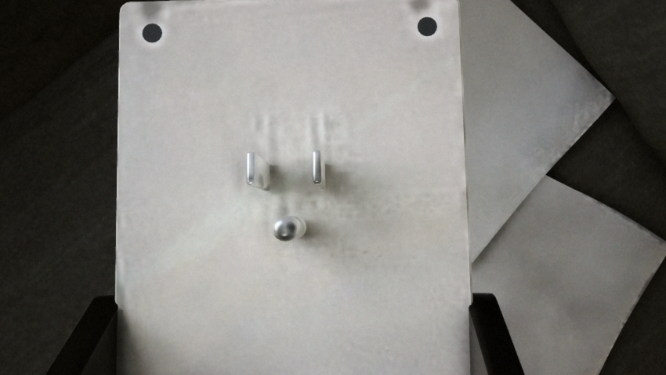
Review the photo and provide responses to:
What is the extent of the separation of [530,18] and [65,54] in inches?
11.77

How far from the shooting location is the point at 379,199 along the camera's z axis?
0.100 meters

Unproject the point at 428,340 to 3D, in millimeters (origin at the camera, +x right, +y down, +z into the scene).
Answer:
(21, 34, 97)

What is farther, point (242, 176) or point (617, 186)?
point (617, 186)

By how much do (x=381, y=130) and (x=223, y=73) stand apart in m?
0.039

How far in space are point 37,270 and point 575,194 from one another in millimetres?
325

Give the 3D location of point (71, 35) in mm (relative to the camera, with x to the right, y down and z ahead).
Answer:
(-166, -96, 289)

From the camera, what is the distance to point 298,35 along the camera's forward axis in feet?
0.342

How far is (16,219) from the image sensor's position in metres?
0.262

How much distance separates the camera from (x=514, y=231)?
27.4 cm

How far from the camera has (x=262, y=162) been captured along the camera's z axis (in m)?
0.092

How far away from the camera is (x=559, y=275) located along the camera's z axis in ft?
0.899

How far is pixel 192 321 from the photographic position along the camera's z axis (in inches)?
3.91

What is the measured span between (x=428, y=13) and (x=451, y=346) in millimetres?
76

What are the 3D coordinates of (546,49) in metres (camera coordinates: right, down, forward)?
(0.133, -0.085, 0.273)

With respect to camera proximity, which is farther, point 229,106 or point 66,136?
point 66,136

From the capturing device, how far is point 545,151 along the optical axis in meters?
0.274

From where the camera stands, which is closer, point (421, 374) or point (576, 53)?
point (421, 374)

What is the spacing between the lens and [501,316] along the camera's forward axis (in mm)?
94

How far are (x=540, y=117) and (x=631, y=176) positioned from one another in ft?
0.245

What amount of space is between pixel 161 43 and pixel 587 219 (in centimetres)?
26.7
